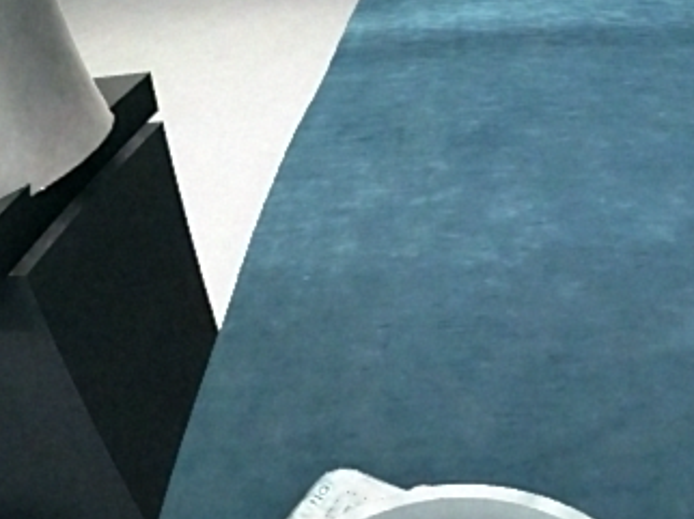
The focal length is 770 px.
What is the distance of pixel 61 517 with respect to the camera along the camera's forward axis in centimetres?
40.3

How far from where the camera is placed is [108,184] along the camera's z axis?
0.357 metres

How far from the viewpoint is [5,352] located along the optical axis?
327 mm

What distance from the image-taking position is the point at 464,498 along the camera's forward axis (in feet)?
0.266

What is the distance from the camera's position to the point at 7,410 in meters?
0.353

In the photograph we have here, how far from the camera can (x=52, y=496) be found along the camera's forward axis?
391 mm

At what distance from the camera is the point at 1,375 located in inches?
13.31

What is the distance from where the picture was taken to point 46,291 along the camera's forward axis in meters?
0.310
